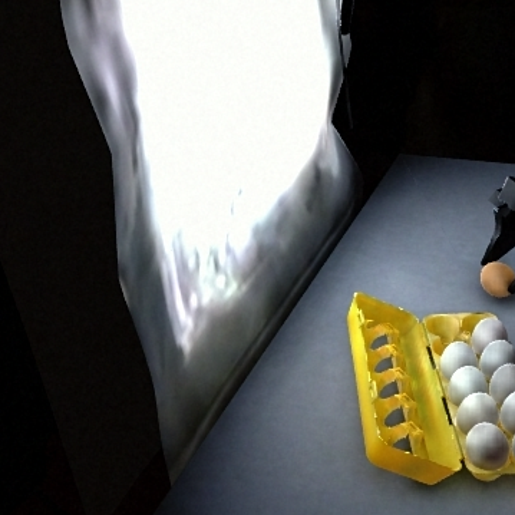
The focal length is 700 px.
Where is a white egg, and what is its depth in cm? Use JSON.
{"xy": [494, 446], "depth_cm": 65.9}
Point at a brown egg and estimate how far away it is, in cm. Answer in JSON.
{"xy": [504, 274], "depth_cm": 92.7}
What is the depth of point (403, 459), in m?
0.66
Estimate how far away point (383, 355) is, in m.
0.80
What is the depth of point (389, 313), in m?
0.88
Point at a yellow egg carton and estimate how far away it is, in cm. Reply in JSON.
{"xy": [426, 388], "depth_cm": 78.6}
